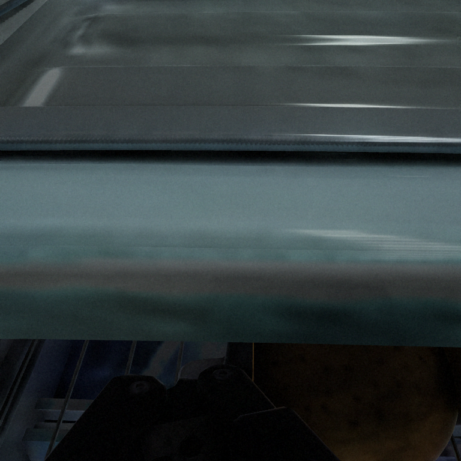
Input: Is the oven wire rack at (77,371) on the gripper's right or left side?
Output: left
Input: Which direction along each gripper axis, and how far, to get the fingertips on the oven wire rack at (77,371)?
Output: left: 9.0 cm, down: 1.8 cm and forward: 0.7 cm
